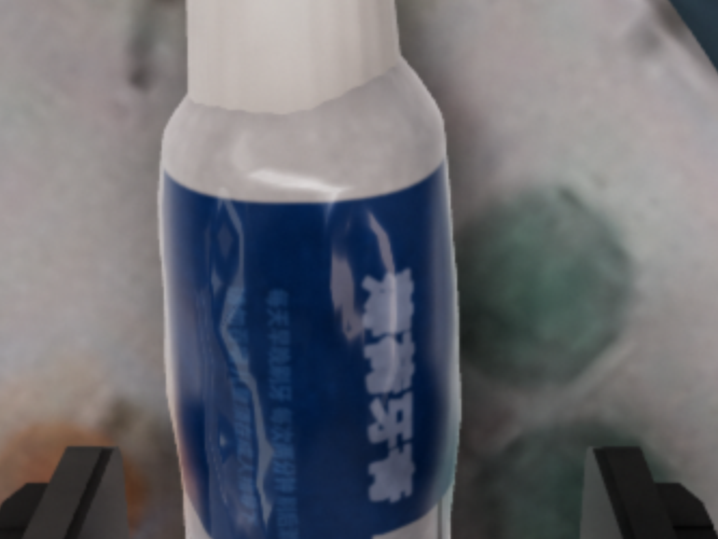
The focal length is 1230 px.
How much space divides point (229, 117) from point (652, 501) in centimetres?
7.1

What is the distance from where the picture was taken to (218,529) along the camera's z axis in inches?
6.51

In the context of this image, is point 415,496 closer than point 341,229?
No

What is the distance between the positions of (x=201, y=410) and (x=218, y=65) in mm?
44

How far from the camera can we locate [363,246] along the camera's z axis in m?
0.142

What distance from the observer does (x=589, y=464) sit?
0.557 ft

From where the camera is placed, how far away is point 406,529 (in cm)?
16.4

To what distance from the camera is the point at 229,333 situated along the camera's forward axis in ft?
0.484

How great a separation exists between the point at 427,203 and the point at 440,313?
0.016 meters

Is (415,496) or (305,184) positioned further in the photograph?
(415,496)

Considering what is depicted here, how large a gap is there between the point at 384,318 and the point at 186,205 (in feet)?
0.088

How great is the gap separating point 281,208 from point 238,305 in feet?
0.045

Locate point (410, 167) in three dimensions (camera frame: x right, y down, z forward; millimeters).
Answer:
(6, -12, 142)

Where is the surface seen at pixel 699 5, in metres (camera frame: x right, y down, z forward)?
(0.047, -0.036, 0.168)

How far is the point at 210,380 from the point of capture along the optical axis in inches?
6.01

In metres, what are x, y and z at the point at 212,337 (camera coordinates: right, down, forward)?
(-0.018, 0.008, 0.149)

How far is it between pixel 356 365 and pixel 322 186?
0.024 m

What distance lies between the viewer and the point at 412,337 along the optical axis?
0.493 feet

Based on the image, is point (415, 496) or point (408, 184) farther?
point (415, 496)

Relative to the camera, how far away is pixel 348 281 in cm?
14.4

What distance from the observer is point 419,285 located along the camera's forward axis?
14.8cm
